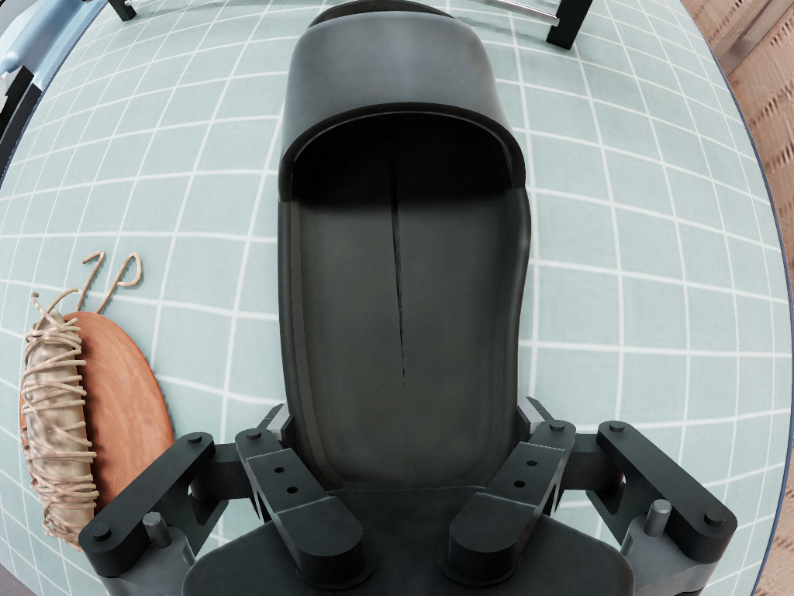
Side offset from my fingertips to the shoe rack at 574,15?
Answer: Right 11.0 cm.
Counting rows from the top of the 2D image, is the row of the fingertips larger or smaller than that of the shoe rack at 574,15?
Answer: Larger.
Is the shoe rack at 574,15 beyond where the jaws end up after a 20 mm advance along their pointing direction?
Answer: Yes.
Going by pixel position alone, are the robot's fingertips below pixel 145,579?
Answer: No.
